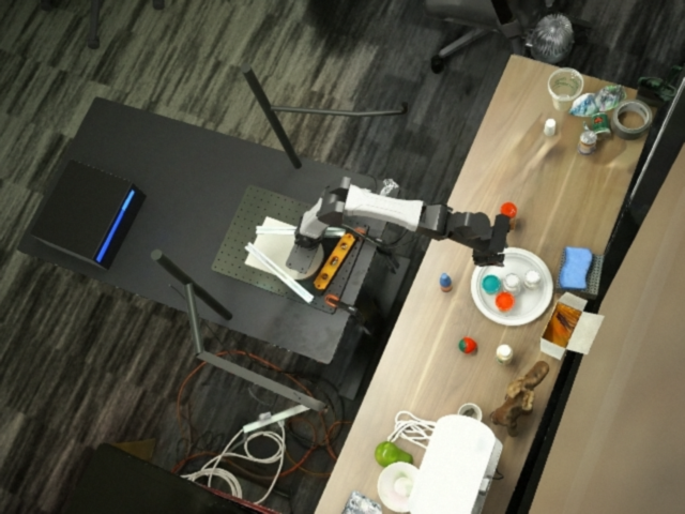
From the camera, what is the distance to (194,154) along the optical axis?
2.743m

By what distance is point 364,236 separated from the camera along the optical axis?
97.97 inches

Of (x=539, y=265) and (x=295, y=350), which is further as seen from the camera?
(x=295, y=350)

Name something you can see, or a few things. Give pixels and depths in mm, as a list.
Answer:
- white rope (411,423): 2169 mm
- tin can (587,135): 2283 mm
- blue kitchen sponge (576,258): 2164 mm
- crumpled plastic bag (598,100): 2341 mm
- white indoor herb planter (458,455): 1844 mm
- yellow open box (584,321): 2105 mm

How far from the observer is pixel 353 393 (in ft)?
10.888

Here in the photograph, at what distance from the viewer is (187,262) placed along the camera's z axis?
262.2cm

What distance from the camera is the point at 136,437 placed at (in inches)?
134.60

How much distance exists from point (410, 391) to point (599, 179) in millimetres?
796

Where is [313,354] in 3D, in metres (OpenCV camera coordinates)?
(-0.088, 0.292, 2.454)

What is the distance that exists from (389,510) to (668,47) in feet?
8.054

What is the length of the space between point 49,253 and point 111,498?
0.847 meters

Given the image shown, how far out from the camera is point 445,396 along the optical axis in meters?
2.197

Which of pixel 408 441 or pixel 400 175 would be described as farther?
pixel 400 175

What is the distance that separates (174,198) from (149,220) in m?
0.109

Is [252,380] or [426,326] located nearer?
[252,380]

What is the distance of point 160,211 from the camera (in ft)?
8.852

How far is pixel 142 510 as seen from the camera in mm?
2345

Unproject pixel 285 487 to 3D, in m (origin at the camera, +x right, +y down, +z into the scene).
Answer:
(-0.225, 0.905, 3.224)
